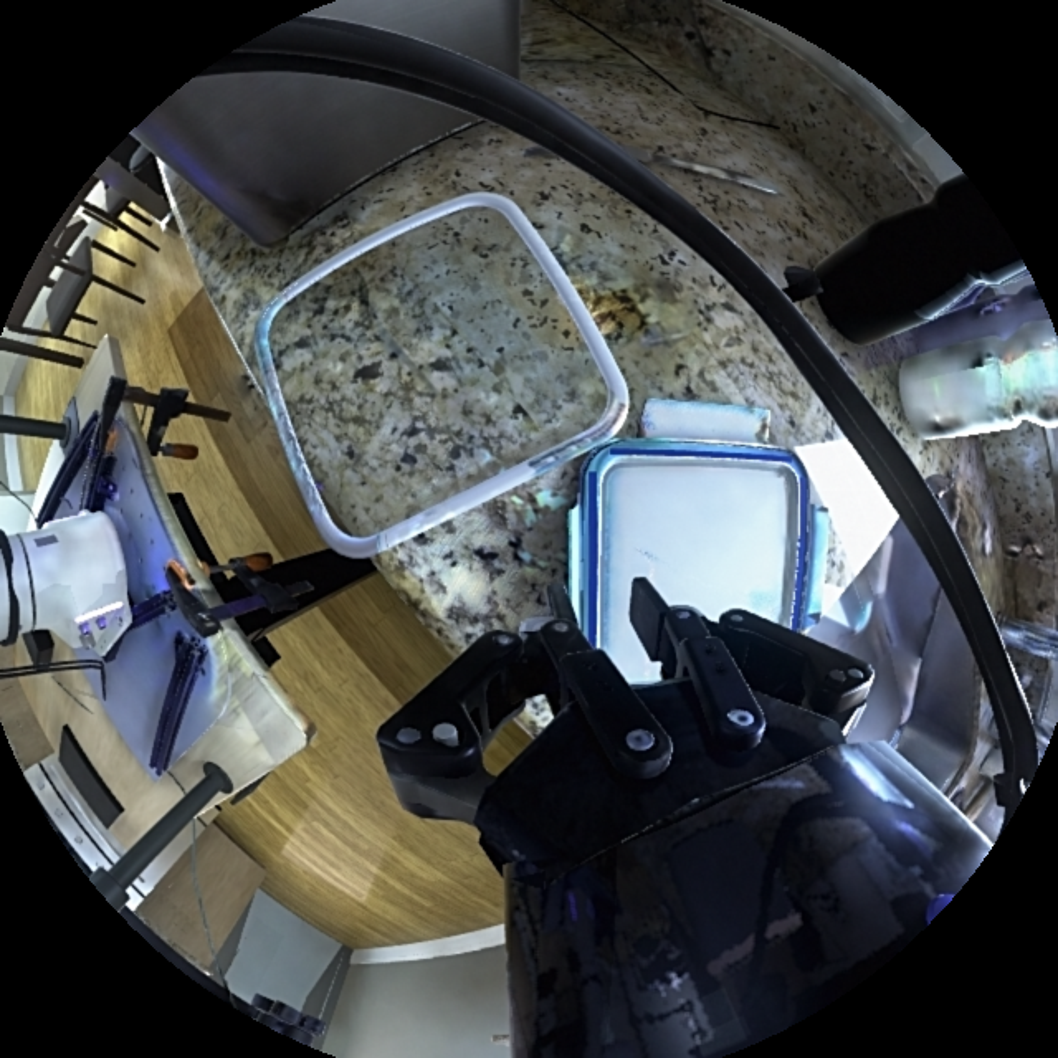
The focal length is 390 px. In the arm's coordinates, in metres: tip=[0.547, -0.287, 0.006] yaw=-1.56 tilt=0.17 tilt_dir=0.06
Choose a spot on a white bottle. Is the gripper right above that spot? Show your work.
White bottle: at (926, 389)
Spot straight below the gripper: (578, 571)
Gap right in the picture: about 0.325 m
Gap up in the picture: about 0.139 m
Picture right, in the arm's axes = (cos(yaw), sin(yaw)) = (cos(-1.56), sin(-1.56)) = (0.011, -1.000)
Picture up, in the arm's axes = (-sin(yaw), cos(yaw)) = (1.000, 0.011)
Move = gap right * picture right + gap up * picture up = 0.325 * (0.011, -1.000) + 0.139 * (1.000, 0.011) = (0.143, -0.323) m
Target = tip + move = (0.547, -0.287) + (0.143, -0.323) = (0.690, -0.610) m
Length of the move = sqrt(0.143^2 + (-0.323)^2) = 0.353 m
Lined up (within 0.02 m)? 0.353 >= 0.02, so no
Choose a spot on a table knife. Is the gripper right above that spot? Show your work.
Table knife: at (714, 172)
Spot straight below the gripper: (578, 571)
Gap right in the picture: about 0.145 m
Gap up in the picture: about 0.331 m
Picture right, in the arm's axes = (cos(yaw), sin(yaw)) = (cos(-1.56), sin(-1.56)) = (0.011, -1.000)
Picture up, in the arm's axes = (-sin(yaw), cos(yaw)) = (1.000, 0.011)
Move = gap right * picture right + gap up * picture up = 0.145 * (0.011, -1.000) + 0.331 * (1.000, 0.011) = (0.333, -0.141) m
Target = tip + move = (0.547, -0.287) + (0.333, -0.141) = (0.880, -0.428) m
Length of the move = sqrt(0.333^2 + (-0.141)^2) = 0.362 m
Lined up (within 0.02 m)? 0.362 >= 0.02, so no
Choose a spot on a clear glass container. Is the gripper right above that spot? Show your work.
Clear glass container: at (394, 442)
Spot straight below the gripper: (578, 571)
Gap right in the picture: about -0.110 m
Gap up in the picture: about 0.082 m
Picture right, in the arm's axes = (cos(yaw), sin(yaw)) = (cos(-1.56), sin(-1.56)) = (0.011, -1.000)
Picture up, in the arm's axes = (-sin(yaw), cos(yaw)) = (1.000, 0.011)
Move = gap right * picture right + gap up * picture up = -0.110 * (0.011, -1.000) + 0.082 * (1.000, 0.011) = (0.081, 0.111) m
Target = tip + move = (0.547, -0.287) + (0.081, 0.111) = (0.628, -0.176) m
Length of the move = sqrt(0.081^2 + 0.111^2) = 0.137 m
Lined up (within 0.02 m)? 0.137 >= 0.02, so no
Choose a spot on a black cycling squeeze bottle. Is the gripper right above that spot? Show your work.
Black cycling squeeze bottle: at (860, 295)
Spot straight below the gripper: (578, 571)
Gap right in the picture: about 0.224 m
Gap up in the picture: about 0.196 m
Picture right, in the arm's axes = (cos(yaw), sin(yaw)) = (cos(-1.56), sin(-1.56)) = (0.011, -1.000)
Picture up, in the arm's axes = (-sin(yaw), cos(yaw)) = (1.000, 0.011)
Move = gap right * picture right + gap up * picture up = 0.224 * (0.011, -1.000) + 0.196 * (1.000, 0.011) = (0.198, -0.222) m
Target = tip + move = (0.547, -0.287) + (0.198, -0.222) = (0.745, -0.509) m
Length of the move = sqrt(0.198^2 + (-0.222)^2) = 0.297 m
Lined up (within 0.02 m)? 0.297 >= 0.02, so no
